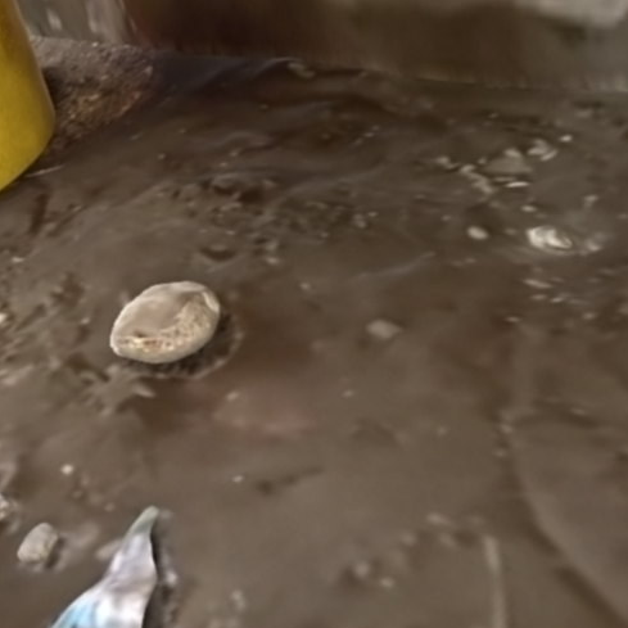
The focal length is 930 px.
Comparing the pale stone near <163, 312> with the crumpled wrapper near <89, 627>, the object at greater depth is the pale stone.
From the viewpoint of this photo, the spot at <425, 450> is 32 cm away.
Between the spot at <185, 622> and the spot at <421, 46>, the one lying at greater depth is the spot at <421, 46>.
